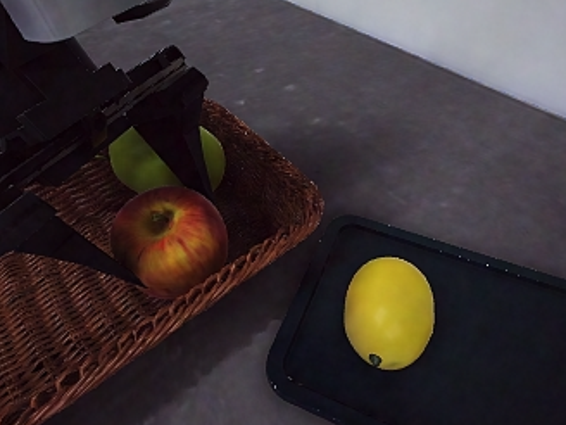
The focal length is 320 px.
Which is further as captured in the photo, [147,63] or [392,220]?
[392,220]

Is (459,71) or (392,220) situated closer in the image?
(392,220)

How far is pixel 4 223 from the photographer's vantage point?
0.444 feet

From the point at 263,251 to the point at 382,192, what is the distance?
16.4 centimetres

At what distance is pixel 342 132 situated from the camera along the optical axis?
385 millimetres

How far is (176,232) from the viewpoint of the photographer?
19.9cm

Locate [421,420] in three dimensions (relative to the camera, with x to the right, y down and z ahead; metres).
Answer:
(0.087, 0.130, 0.186)

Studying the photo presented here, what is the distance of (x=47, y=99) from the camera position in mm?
146

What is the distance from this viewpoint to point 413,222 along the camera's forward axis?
0.294 meters

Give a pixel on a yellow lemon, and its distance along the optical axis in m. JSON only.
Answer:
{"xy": [404, 301], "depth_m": 0.177}

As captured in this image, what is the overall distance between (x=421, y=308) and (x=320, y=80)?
0.368m

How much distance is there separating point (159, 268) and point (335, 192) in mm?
189

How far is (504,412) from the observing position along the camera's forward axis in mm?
185

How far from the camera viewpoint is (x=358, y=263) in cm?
26.2

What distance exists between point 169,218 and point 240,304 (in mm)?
88

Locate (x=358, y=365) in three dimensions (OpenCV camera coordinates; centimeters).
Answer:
(5.2, 10.5, 21.0)

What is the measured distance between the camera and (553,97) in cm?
38.8

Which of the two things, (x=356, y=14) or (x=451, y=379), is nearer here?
(x=451, y=379)
